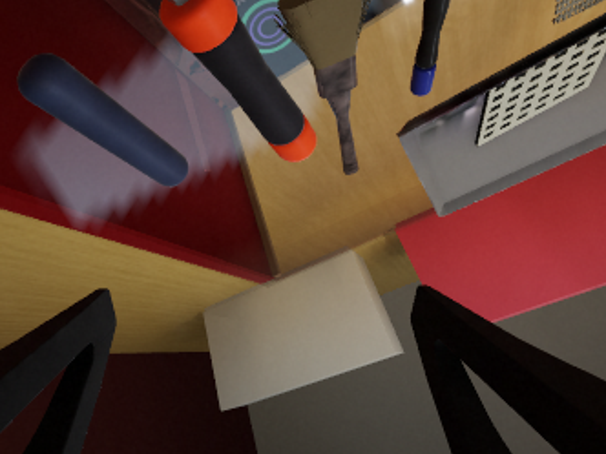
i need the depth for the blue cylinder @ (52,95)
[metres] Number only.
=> 0.142
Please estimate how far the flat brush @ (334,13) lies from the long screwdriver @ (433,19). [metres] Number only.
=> 0.060
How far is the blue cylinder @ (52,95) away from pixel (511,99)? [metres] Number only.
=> 0.319
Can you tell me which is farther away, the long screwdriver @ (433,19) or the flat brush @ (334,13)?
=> long screwdriver
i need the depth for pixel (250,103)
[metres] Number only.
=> 0.183
